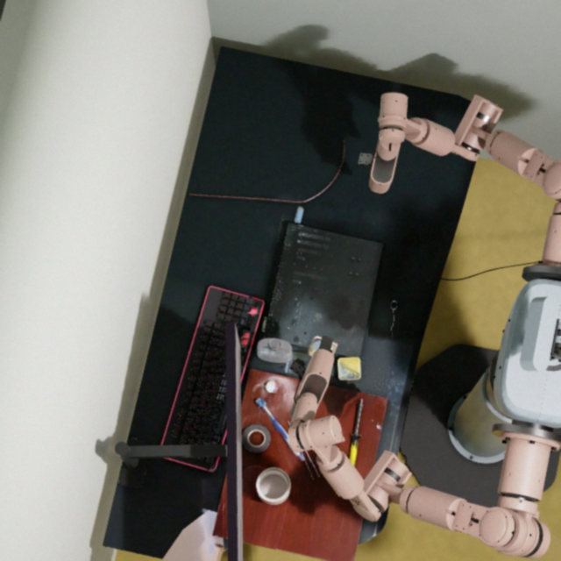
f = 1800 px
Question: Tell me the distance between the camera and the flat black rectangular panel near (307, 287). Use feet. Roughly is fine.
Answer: 15 ft

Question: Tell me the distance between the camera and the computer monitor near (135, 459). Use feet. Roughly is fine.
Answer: 14 ft

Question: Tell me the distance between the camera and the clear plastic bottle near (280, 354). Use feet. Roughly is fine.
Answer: 14 ft

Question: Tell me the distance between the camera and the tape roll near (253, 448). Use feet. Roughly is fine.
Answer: 14 ft

